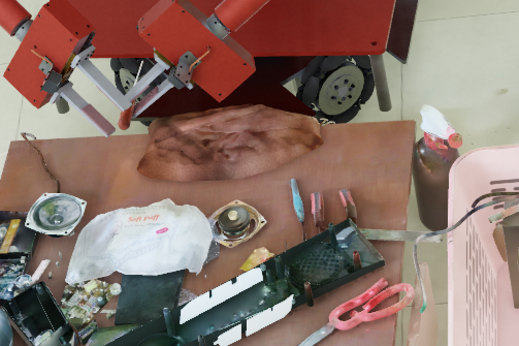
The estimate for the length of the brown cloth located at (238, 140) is 0.28m.
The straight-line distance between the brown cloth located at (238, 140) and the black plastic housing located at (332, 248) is 0.29m.
